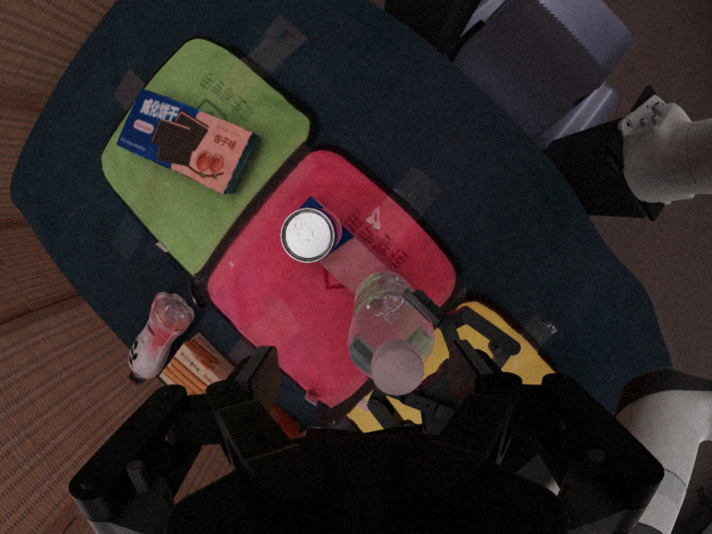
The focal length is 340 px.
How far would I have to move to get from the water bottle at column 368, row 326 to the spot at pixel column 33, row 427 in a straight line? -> 871 mm
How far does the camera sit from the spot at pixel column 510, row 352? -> 246 mm
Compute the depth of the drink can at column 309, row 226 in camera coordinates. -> 310 mm
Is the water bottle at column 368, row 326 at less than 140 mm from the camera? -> nope
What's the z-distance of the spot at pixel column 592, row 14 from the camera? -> 362 mm
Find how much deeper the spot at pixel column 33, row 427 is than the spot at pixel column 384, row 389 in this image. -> 266 mm
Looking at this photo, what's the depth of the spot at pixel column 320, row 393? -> 497 mm
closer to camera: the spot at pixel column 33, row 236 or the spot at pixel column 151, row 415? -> the spot at pixel column 151, row 415
